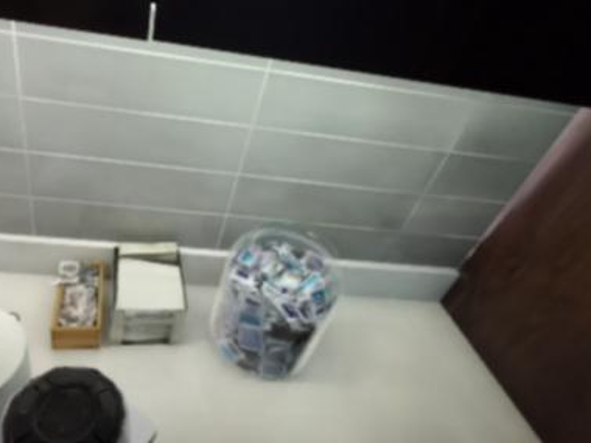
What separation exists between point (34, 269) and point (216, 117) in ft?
1.72

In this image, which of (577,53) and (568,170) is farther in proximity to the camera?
(568,170)

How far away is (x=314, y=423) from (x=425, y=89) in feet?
2.06

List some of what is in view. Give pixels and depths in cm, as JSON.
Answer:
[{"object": "folded napkins", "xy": [145, 254], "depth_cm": 75.4}, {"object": "clear jar", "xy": [279, 334], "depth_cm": 68.4}, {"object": "silver napkin holder", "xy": [118, 320], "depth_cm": 65.6}, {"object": "wooden box", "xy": [73, 338], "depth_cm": 63.9}, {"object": "napkin dispenser", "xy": [154, 289], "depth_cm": 71.0}]

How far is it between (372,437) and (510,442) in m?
0.28

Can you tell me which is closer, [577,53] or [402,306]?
[577,53]

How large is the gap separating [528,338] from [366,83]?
2.011ft

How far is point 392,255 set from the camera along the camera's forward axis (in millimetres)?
1034

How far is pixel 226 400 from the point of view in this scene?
711mm

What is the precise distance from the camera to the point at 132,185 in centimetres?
70.6

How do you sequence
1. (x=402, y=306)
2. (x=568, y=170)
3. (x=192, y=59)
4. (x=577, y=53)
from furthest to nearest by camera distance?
(x=402, y=306)
(x=568, y=170)
(x=192, y=59)
(x=577, y=53)

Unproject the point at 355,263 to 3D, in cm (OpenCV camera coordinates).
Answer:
(11.5, 9.6, 100.5)

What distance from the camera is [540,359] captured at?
925mm

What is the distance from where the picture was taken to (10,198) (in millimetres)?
638

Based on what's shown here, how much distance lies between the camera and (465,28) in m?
0.35

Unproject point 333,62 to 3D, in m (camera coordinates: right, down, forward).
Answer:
(0.023, -0.129, 0.328)

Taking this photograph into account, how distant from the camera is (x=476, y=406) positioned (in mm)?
924

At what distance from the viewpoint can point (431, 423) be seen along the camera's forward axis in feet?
2.78
